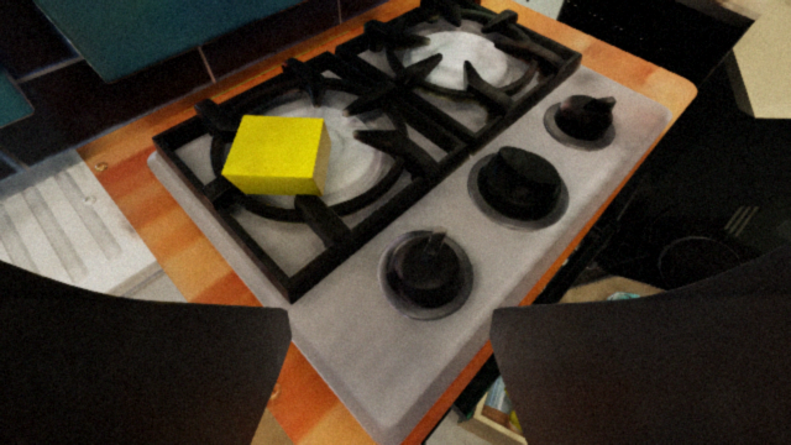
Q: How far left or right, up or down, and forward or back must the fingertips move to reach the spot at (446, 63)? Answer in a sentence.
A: Using the gripper's own axes, the move from the fingertips to the spot at (446, 63) is 40 mm right, 60 mm up and 211 mm forward.
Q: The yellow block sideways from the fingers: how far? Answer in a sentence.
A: The lateral move that lines the hand up with the yellow block is 45 mm left.
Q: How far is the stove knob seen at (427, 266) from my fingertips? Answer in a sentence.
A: The distance from the fingertips to the stove knob seen at (427, 266) is 61 mm.
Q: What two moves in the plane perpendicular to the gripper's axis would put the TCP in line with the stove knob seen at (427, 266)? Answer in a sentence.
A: The sideways and vertical offset from the gripper's axis to the stove knob seen at (427, 266) is 16 mm right and 18 mm down.
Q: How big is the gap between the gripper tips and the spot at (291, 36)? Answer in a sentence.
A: The spot at (291, 36) is located 288 mm from the end effector's fingertips.
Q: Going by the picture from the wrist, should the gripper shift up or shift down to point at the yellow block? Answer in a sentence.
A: To point straight at the yellow block, the robot's hand shifts in its camera picture up.
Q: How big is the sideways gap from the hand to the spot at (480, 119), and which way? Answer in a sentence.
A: The lateral move that lines the hand up with the spot at (480, 119) is 61 mm right.
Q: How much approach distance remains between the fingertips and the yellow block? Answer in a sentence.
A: Only counting the approach direction, the yellow block is forward of the fingertip plane by 71 mm.
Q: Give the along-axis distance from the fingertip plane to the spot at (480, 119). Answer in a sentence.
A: The remaining forward travel before the fingers are even with the spot at (480, 119) is 171 mm.
